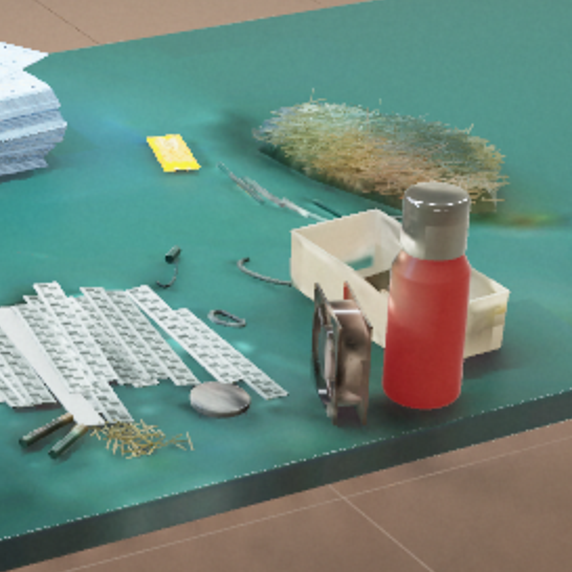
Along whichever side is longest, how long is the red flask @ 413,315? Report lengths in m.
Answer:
0.26 m
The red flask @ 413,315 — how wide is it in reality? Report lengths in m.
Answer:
0.09 m
